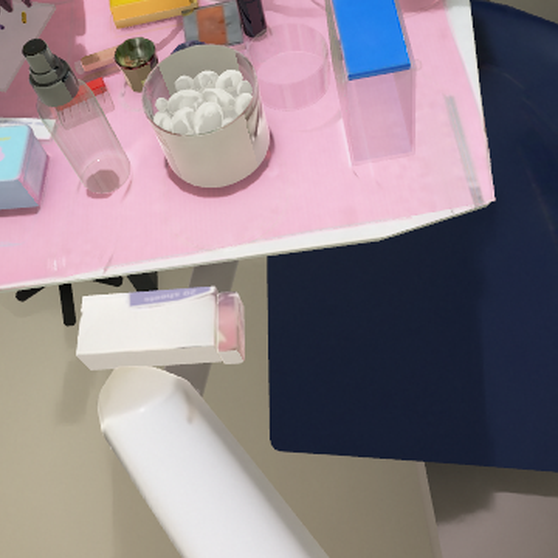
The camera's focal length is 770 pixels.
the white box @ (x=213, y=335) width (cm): 4.9
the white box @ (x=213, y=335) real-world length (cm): 10.7
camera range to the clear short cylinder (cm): 56.2
